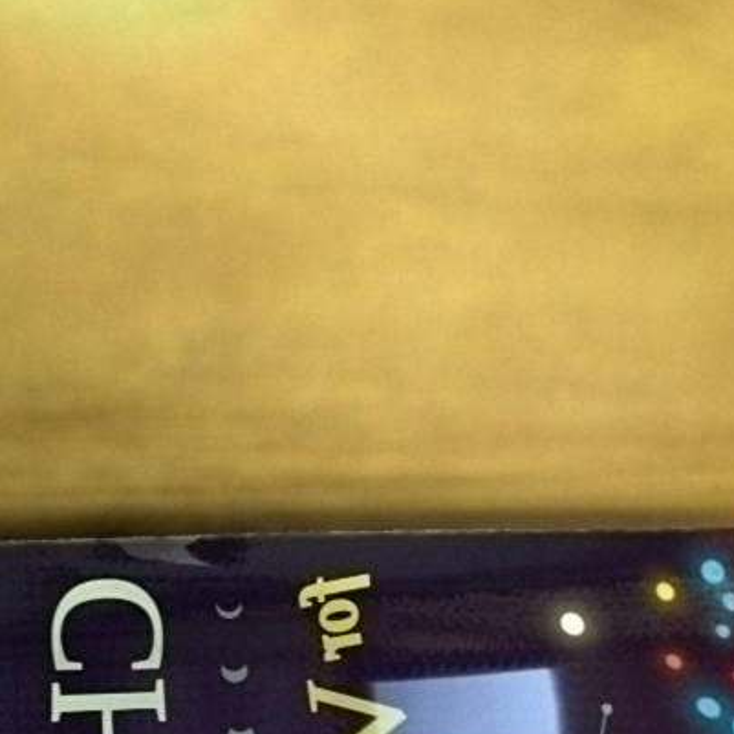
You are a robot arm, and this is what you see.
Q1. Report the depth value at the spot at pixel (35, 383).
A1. 7.7 inches

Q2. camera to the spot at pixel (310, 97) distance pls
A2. 7.8 inches

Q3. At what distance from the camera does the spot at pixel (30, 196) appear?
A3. 7.5 inches

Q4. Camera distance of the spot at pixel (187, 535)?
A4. 8.2 inches

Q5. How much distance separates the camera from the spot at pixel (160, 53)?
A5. 7.6 inches

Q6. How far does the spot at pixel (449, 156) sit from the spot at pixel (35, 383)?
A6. 2.9 inches

